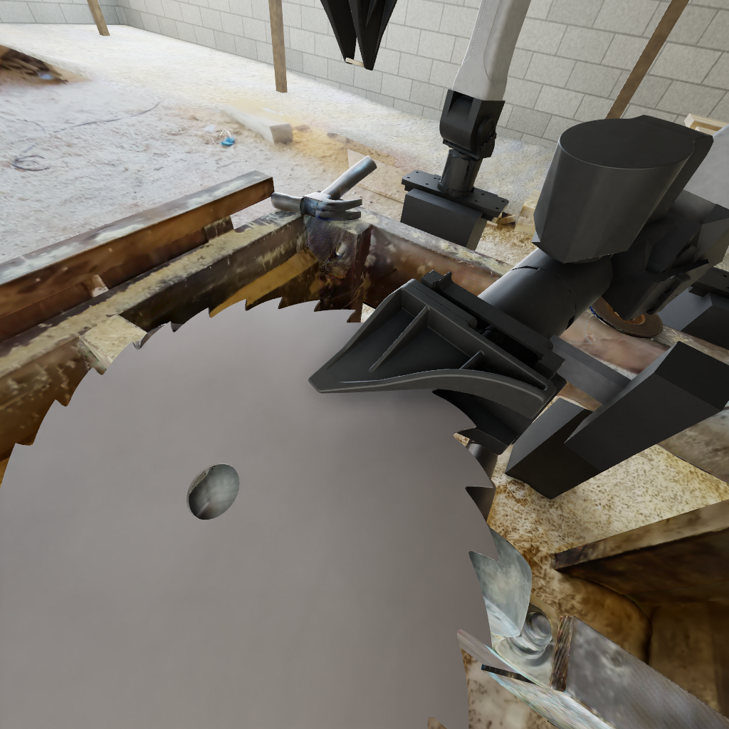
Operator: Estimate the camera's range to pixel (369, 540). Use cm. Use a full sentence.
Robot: The picture puts pixel (369, 540) at a depth of 15.5 centimeters.
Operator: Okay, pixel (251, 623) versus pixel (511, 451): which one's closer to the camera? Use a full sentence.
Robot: Weighing pixel (251, 623) against pixel (511, 451) for camera distance, the nearer is pixel (251, 623).
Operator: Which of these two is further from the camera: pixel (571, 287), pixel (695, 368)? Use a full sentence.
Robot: Between pixel (571, 287) and pixel (695, 368), the more distant from the lens is pixel (571, 287).
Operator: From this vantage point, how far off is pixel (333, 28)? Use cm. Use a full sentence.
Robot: In camera coordinates, pixel (333, 28) has a depth of 32.6 centimeters.
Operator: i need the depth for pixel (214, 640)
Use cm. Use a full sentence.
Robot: The picture puts pixel (214, 640) at a depth of 14.0 centimeters.
